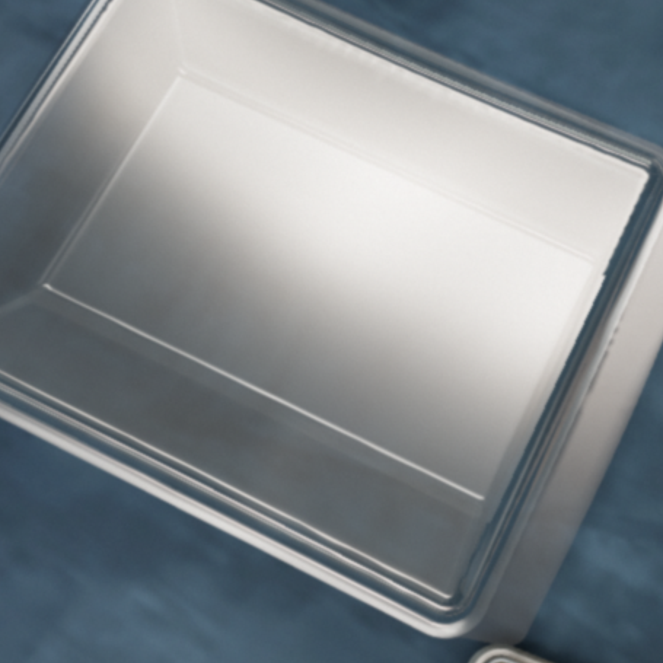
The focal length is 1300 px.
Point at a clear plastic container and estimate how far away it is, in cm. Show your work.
Position in the image: (236, 134)
Endpoints: (7, 122), (624, 431)
Size in the image = sqrt((624 - 7)^2 + (431 - 122)^2) = 690 px
Physical size: about 14.9 cm
Distance = focal length * physical size / size in the image = 1300 * 14.9 / 690 = 28.1 cm
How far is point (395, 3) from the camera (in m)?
0.34
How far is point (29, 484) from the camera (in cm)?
29.0
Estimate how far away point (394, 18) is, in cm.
33.4
